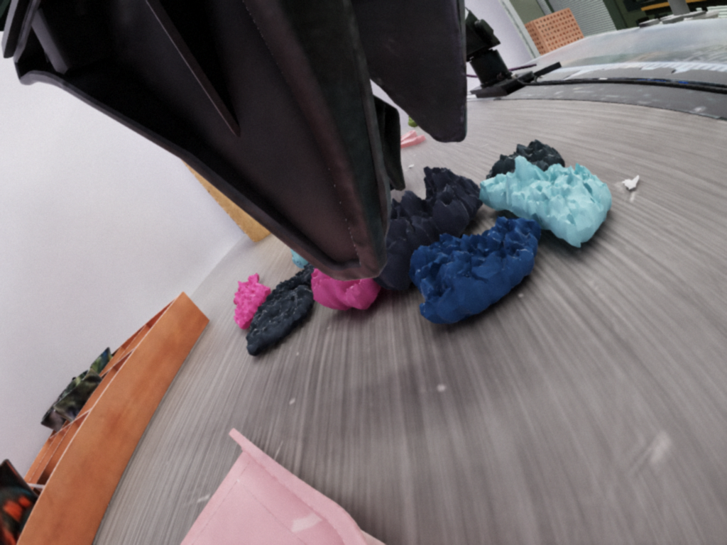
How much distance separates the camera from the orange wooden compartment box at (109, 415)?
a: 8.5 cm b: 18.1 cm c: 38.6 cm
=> b
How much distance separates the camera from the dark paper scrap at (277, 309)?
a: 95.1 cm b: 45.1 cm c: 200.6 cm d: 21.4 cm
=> d
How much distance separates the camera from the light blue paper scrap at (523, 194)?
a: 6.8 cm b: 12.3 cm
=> b
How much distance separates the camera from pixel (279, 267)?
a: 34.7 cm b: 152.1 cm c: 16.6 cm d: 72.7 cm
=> a
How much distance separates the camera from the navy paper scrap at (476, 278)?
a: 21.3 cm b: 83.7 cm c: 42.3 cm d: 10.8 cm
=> d
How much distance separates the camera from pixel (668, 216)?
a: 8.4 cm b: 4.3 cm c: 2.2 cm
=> a
